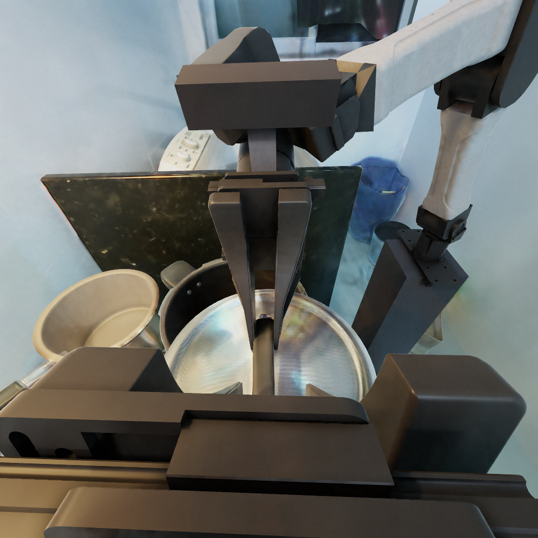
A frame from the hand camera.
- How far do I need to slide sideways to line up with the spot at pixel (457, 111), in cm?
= 25.2 right
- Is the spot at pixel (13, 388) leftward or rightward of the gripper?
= left
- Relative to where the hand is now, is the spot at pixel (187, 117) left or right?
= left
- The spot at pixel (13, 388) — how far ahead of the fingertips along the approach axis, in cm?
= 10.4
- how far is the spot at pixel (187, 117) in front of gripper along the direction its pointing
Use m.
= 0.065
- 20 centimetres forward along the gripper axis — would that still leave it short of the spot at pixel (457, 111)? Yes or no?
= yes
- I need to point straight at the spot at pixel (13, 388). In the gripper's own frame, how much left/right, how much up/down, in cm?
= 32.9 left, then 13.8 down
